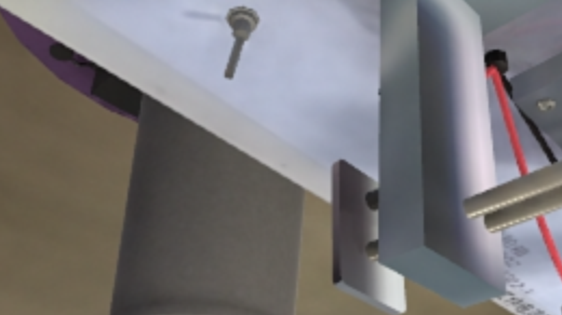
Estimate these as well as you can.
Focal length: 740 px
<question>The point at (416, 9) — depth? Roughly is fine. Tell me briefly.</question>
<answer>Around 6 in.</answer>
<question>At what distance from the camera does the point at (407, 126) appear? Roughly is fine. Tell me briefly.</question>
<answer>Somewhere near 5 in.</answer>
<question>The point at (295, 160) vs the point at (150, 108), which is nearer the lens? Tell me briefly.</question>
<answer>The point at (295, 160), it seems.</answer>
